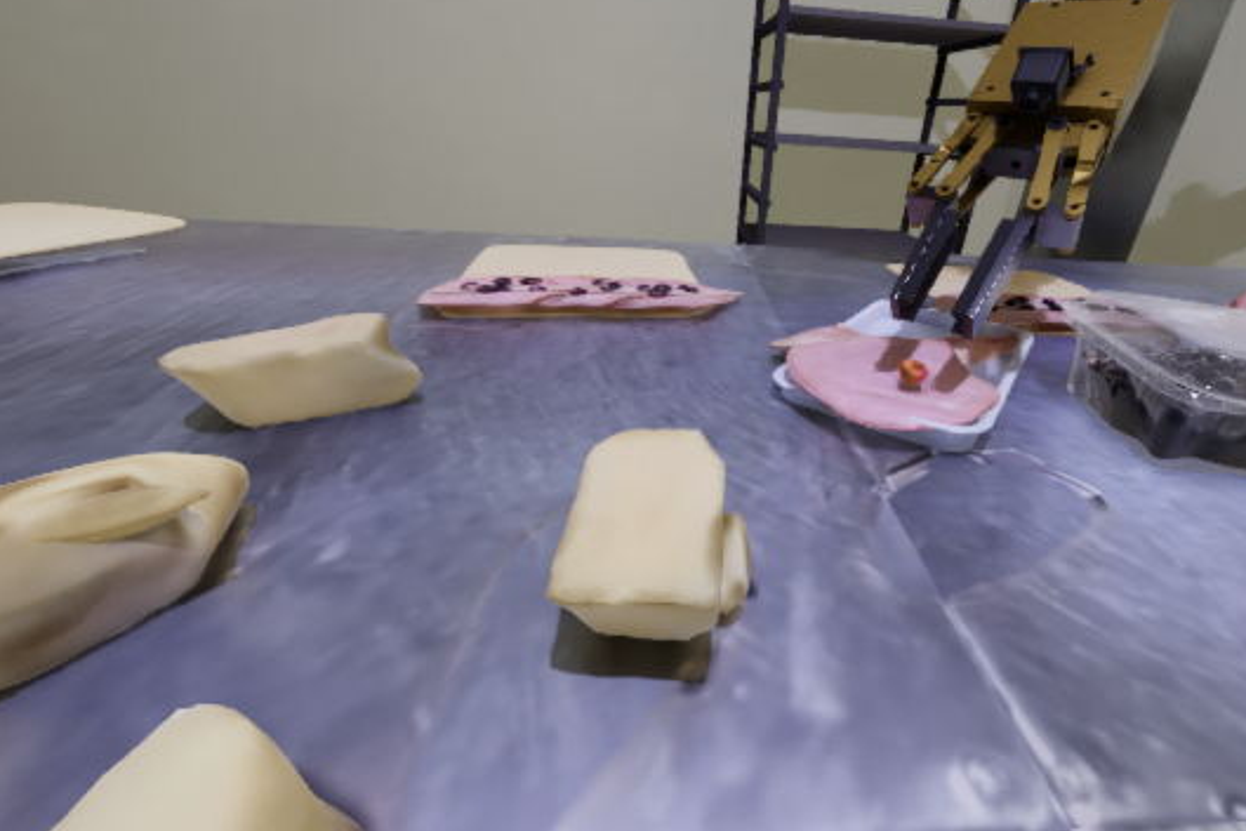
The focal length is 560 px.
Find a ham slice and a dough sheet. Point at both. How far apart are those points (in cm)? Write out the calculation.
Ham slice: at (957, 401), depth ≈ 31.7 cm
Dough sheet: at (615, 267), depth ≈ 58.9 cm
Difference across the image ≈ 28.1 cm
Depth difference = 58.9 - 31.7 = 27.2 cm
Total distance = sqrt(difference across the image^2 + depth difference^2) = sqrt(28.1^2 + 27.2^2) = 39.1 cm
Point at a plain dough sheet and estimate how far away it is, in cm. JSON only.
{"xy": [62, 229], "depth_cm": 58.4}
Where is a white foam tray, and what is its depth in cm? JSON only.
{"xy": [964, 434], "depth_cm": 29.1}
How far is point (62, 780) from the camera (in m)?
0.14
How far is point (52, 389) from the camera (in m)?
0.30
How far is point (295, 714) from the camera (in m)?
0.16
